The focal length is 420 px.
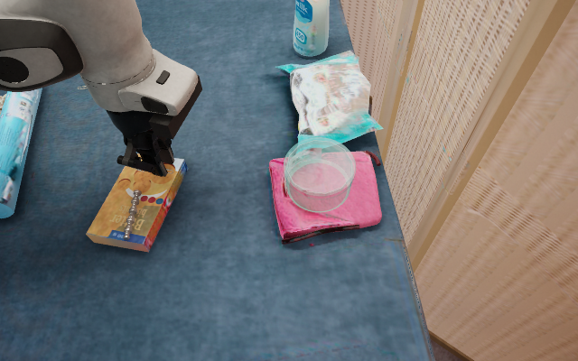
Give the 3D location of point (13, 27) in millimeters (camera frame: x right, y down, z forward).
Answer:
(-254, -142, 388)

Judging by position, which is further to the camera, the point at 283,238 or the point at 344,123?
the point at 344,123

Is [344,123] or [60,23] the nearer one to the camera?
[60,23]

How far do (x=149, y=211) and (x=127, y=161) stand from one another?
4.22 inches

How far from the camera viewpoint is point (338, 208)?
2.113 feet

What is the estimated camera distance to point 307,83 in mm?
774

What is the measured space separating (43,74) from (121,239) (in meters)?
0.274

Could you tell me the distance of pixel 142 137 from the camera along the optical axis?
0.570m

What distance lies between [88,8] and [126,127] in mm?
173

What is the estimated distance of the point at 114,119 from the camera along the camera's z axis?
535 mm

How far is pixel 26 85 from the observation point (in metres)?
0.425

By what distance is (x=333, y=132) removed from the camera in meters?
0.720

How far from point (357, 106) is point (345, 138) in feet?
0.204

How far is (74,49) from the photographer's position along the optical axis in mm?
422

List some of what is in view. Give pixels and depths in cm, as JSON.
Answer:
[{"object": "clear plastic jar", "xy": [329, 204], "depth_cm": 61.7}]

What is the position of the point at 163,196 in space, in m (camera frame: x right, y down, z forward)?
(-0.197, 0.025, 0.656)

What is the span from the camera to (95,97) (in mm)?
498
